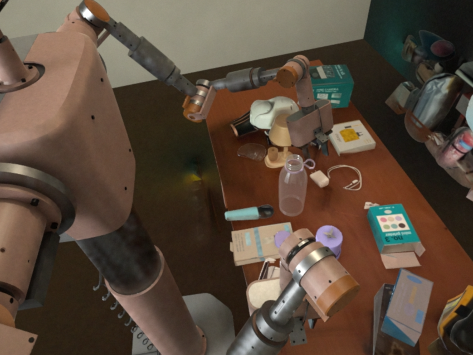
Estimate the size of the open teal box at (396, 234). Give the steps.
Real span ≈ 17.3 cm
Endpoints: (386, 205), (407, 266)
Apparent span = √((407 − 386)² + (266 − 205)²) = 65 px
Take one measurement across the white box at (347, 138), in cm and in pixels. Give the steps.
Real span ≈ 13.7 cm
Endpoints: (331, 142), (369, 133)
Apparent span = √((369 − 331)² + (142 − 133)²) = 39 px
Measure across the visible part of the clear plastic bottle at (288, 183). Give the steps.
Real span ≈ 8.1 cm
Endpoints: (278, 181), (306, 189)
Apparent span = √((306 − 278)² + (189 − 181)²) = 29 px
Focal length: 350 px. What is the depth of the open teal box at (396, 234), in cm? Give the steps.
Depth = focal length × real span ÷ apparent span = 350 × 17.3 ÷ 65 = 93.2 cm
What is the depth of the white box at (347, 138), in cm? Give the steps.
Depth = focal length × real span ÷ apparent span = 350 × 13.7 ÷ 39 = 122.9 cm
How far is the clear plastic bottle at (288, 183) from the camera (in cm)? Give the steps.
Depth = focal length × real span ÷ apparent span = 350 × 8.1 ÷ 29 = 97.8 cm
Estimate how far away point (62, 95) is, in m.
0.513
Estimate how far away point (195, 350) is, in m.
1.489
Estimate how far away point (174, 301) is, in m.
1.153
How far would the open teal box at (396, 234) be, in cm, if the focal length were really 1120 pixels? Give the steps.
Depth = focal length × real span ÷ apparent span = 1120 × 17.3 ÷ 65 = 298.1 cm
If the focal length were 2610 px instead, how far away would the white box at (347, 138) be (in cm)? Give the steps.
Depth = focal length × real span ÷ apparent span = 2610 × 13.7 ÷ 39 = 916.8 cm
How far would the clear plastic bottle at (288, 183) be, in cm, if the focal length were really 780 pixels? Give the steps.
Depth = focal length × real span ÷ apparent span = 780 × 8.1 ÷ 29 = 217.9 cm
